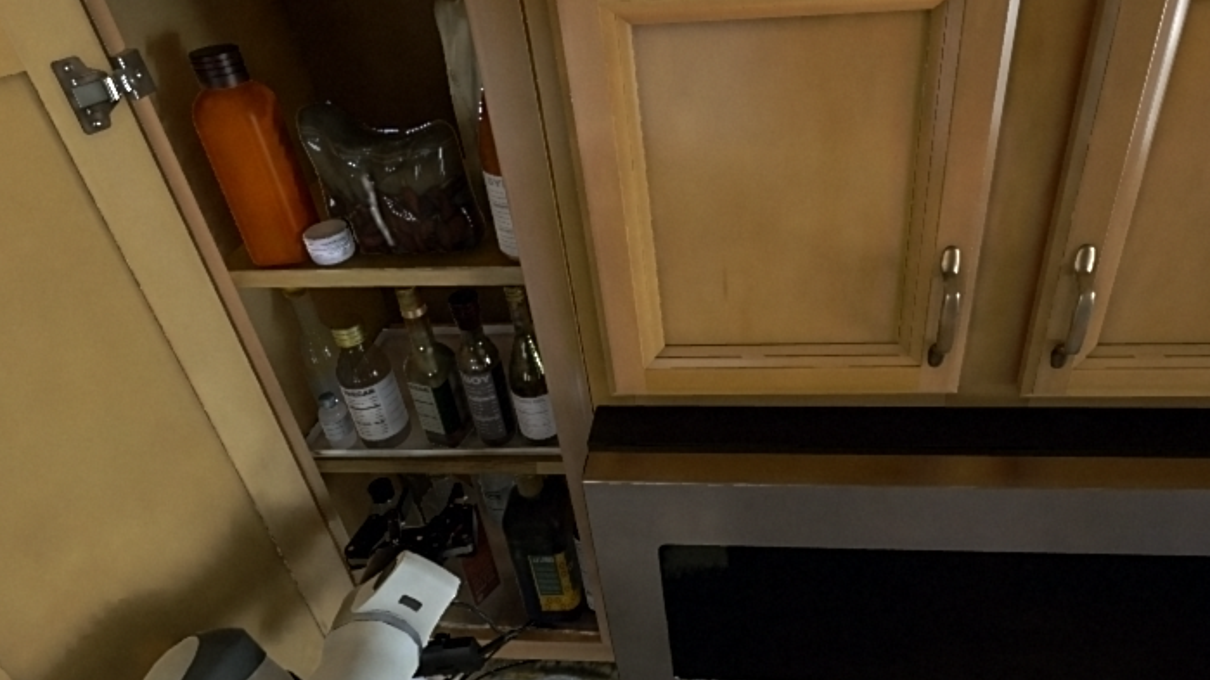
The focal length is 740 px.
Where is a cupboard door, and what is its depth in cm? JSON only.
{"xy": [707, 104], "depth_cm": 56.4}
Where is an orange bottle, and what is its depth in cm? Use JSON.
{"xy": [248, 118], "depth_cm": 65.6}
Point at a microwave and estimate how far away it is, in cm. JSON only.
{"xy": [701, 561], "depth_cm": 70.9}
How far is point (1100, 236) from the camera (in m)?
0.587
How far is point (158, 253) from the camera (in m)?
0.644
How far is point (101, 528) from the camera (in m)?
0.635
